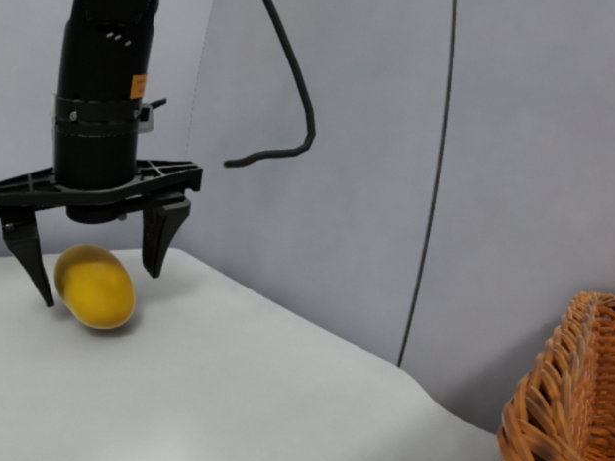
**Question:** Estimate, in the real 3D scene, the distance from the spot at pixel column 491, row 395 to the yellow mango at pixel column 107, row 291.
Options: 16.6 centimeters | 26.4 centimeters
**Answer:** 26.4 centimeters

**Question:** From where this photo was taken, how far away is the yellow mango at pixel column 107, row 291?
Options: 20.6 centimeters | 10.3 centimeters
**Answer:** 20.6 centimeters

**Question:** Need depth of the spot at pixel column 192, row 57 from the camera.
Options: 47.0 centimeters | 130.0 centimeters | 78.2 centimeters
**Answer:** 47.0 centimeters

